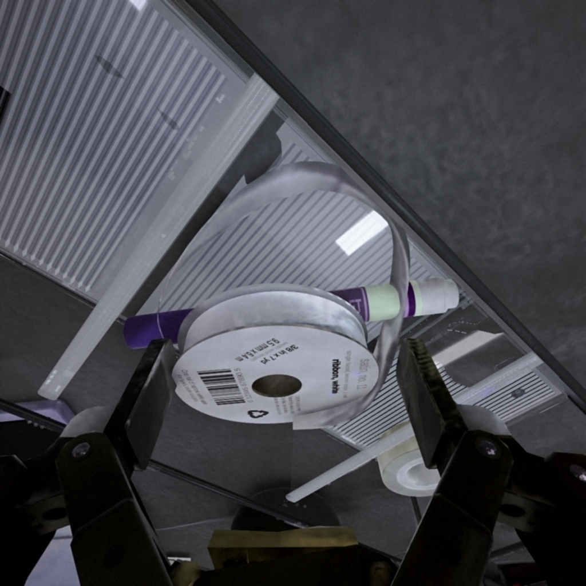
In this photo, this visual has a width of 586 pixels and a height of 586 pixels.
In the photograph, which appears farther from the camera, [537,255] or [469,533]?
[537,255]

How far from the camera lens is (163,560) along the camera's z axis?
0.075 m

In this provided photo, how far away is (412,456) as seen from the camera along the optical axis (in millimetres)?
180

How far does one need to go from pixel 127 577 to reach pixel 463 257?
0.477ft

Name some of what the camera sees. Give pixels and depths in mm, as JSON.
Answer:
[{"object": "white ribbon spool", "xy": [323, 372], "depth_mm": 126}]

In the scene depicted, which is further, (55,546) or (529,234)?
(55,546)

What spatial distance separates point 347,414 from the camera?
0.147 meters

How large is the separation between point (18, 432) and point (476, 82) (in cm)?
27.3

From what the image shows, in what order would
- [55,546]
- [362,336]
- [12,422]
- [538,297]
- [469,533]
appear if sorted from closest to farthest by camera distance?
[469,533] < [362,336] < [538,297] < [12,422] < [55,546]

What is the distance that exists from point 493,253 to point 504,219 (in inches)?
0.59

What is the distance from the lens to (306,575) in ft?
0.207

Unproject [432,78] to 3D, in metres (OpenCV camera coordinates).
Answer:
(0.044, -0.068, 0.104)

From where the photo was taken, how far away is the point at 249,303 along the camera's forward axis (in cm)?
11.3

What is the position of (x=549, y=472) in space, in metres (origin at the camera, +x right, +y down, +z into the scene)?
(0.060, 0.042, 0.077)

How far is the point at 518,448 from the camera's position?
86 mm

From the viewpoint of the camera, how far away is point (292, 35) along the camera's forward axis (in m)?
0.098

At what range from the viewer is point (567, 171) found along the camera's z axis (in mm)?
121

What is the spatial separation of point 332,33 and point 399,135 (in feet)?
0.122
